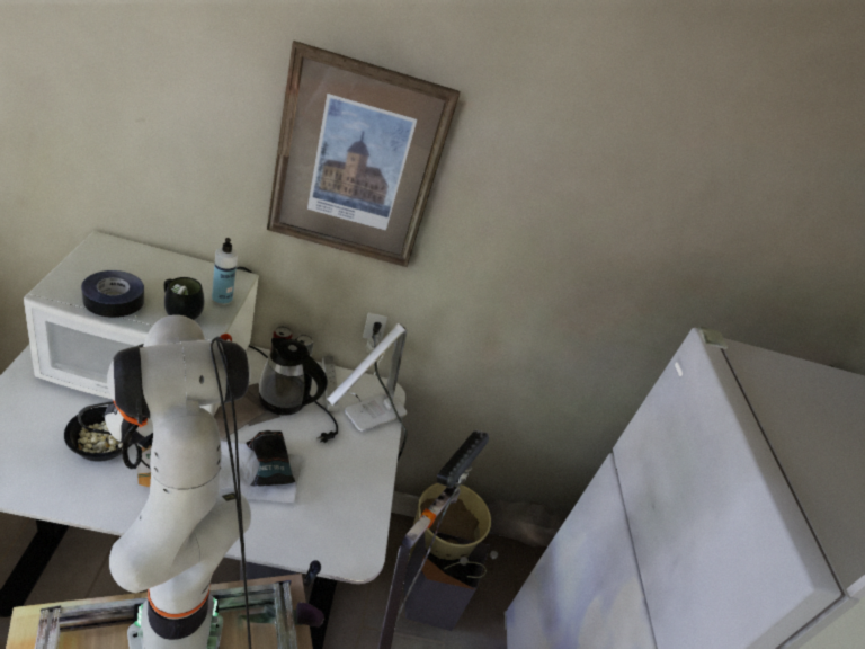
(1) Please work out how wide the glass electric kettle located at column 292, row 365 is.
a. 0.21 metres
b. 0.07 metres
c. 0.04 metres
d. 0.12 metres
Solution: a
(2) Depth of the blue soap bottle located at column 228, row 260 from the viewer?
a. 3.71 metres
b. 7.62 metres
c. 1.80 metres
Solution: c
